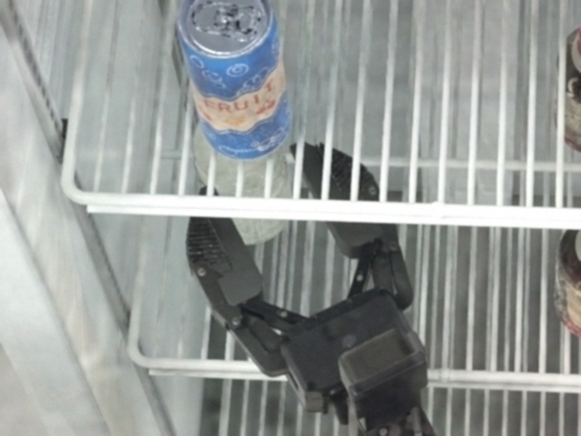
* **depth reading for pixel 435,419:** 199 cm
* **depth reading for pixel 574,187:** 205 cm
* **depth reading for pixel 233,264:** 140 cm
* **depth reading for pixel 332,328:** 137 cm
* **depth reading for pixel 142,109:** 162 cm
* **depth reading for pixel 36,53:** 124 cm
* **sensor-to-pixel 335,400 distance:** 137 cm
